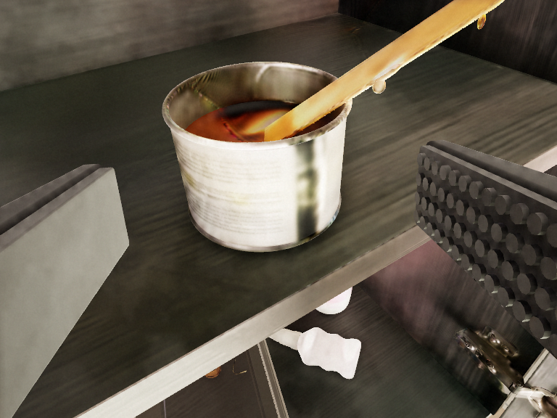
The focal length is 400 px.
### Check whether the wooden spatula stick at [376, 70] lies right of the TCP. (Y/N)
Y

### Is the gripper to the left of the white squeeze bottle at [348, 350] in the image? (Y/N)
Y

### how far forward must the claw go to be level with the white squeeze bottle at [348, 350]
~10.7 inches

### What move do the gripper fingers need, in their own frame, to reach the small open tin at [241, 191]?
0.3 inches left; 0.4 inches down; 0.8 inches forward

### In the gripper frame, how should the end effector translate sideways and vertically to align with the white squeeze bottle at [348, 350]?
4.0 inches right; 11.2 inches down

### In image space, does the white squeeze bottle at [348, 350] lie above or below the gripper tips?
below

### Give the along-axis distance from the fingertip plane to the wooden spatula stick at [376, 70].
~1.3 inches

